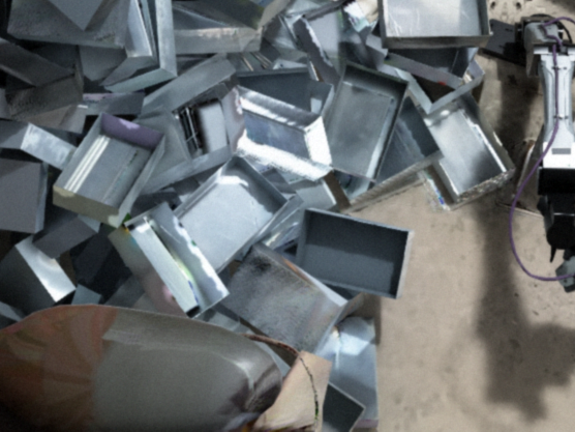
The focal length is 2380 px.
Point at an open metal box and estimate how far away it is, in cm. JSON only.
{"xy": [364, 265], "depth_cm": 443.0}
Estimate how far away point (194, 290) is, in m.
4.307
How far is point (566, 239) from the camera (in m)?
4.178
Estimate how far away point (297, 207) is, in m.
4.469
